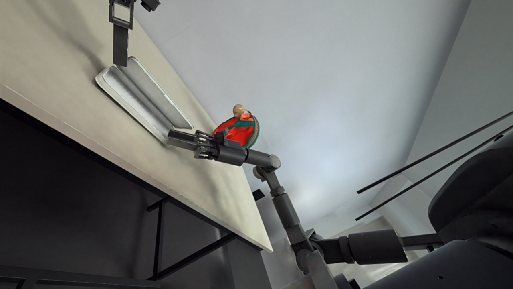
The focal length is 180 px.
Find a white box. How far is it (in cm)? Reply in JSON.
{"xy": [146, 107], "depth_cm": 45.5}
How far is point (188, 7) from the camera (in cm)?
81.9
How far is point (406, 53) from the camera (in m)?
1.42
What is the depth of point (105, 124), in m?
0.30
